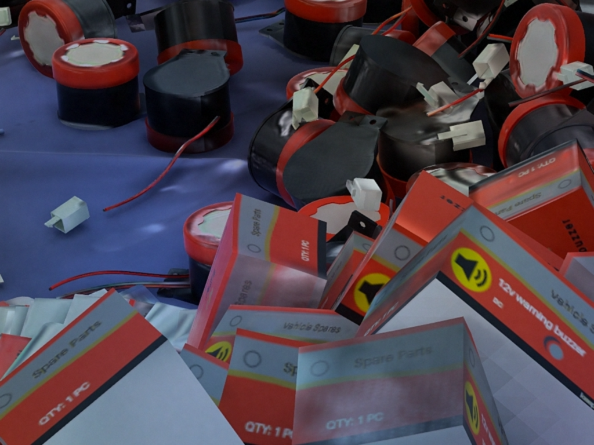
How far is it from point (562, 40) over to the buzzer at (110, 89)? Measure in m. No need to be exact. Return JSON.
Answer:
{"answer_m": 0.3}
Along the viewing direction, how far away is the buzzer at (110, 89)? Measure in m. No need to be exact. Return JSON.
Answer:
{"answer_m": 1.3}
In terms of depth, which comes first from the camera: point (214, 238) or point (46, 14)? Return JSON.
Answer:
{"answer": "point (214, 238)"}
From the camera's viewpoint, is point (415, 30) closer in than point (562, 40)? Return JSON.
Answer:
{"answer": false}
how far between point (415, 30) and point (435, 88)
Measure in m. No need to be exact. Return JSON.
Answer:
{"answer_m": 0.2}
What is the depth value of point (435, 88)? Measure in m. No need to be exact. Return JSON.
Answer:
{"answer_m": 1.2}
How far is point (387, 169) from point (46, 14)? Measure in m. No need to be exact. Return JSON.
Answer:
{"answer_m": 0.3}
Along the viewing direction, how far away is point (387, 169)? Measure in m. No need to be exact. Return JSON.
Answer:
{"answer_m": 1.2}
